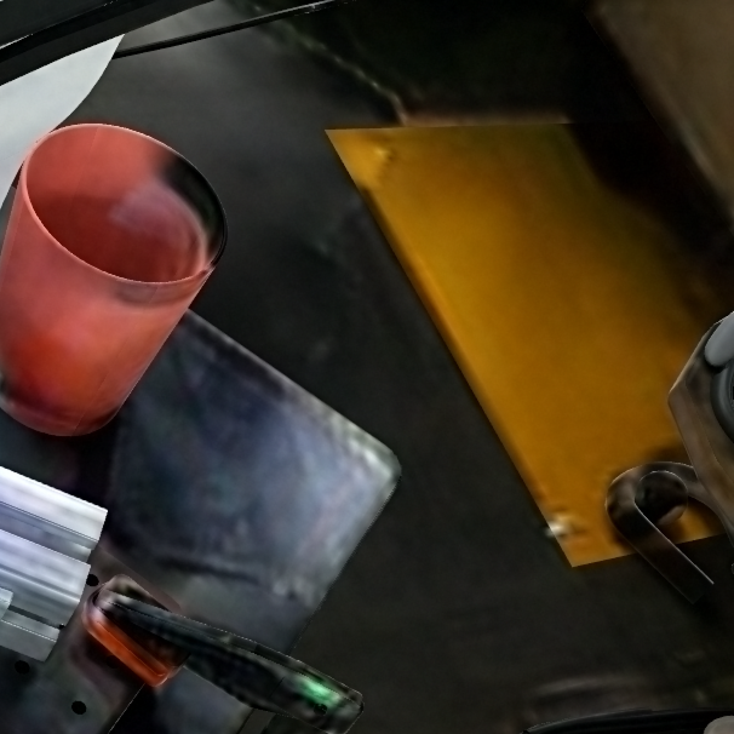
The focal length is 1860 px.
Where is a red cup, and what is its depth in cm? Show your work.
Pixel: (104, 269)
Opposite edges: (7, 226), (169, 334)
Apparent span = √((169 - 7)² + (334 - 226)²) = 195 px
Real span ≈ 7.5 cm
Depth = focal length · real span / apparent span = 1860 · 7.5 / 195 = 71.5 cm
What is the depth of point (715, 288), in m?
2.343
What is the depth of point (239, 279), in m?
2.003
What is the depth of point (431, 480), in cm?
194.2
